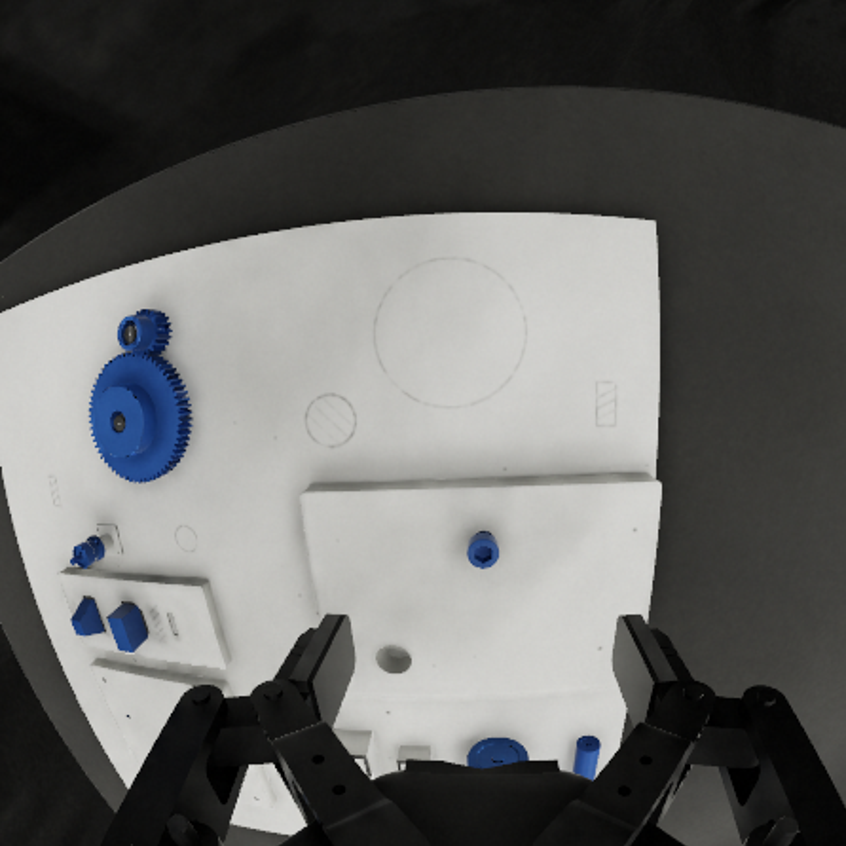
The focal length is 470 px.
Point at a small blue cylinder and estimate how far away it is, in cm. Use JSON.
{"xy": [477, 545], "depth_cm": 17.8}
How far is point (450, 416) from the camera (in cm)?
19.3
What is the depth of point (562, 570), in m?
0.197
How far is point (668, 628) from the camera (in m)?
0.230
